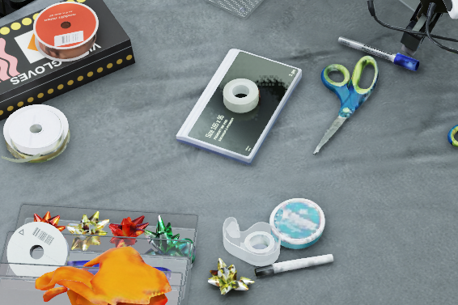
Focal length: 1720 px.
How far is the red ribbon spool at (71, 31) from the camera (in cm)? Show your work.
Actual size ≈ 9.5 cm
Opposite edges: (33, 31), (96, 31)
Apparent size = 96 − 33 = 63 px
Distance = focal length × actual size ÷ apparent size = 1720 × 9.5 ÷ 63 = 259.4 cm
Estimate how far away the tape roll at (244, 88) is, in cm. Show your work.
Actual size ≈ 5.4 cm
Opposite edges: (223, 95), (259, 95)
Apparent size = 259 − 223 = 36 px
Distance = focal length × actual size ÷ apparent size = 1720 × 5.4 ÷ 36 = 258.0 cm
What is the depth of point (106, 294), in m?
2.21
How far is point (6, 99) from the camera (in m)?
2.58
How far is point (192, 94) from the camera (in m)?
2.62
